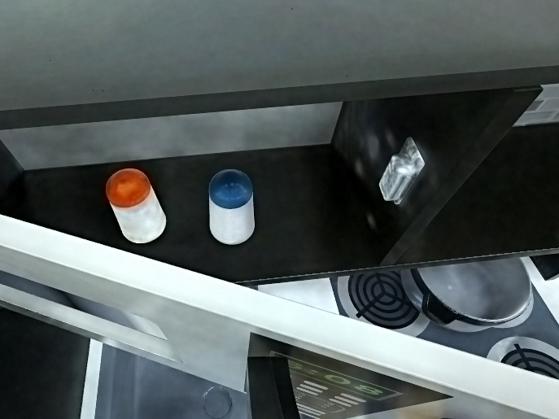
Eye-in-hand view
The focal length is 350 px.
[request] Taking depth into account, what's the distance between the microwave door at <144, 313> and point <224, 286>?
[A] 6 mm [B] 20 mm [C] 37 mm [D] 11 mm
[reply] [C] 37 mm
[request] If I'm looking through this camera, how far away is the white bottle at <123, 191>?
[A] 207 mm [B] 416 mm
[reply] [A] 207 mm
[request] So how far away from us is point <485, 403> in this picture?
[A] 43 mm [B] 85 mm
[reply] [B] 85 mm
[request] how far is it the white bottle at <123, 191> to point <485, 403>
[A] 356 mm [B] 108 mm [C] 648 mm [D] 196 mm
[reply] [D] 196 mm
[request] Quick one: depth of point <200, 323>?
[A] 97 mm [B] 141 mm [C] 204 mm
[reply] [A] 97 mm
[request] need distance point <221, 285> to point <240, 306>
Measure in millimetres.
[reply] 7 mm.
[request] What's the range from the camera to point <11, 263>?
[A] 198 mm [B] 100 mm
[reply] [B] 100 mm
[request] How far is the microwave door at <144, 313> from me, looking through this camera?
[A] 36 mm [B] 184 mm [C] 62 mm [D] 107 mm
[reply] [D] 107 mm
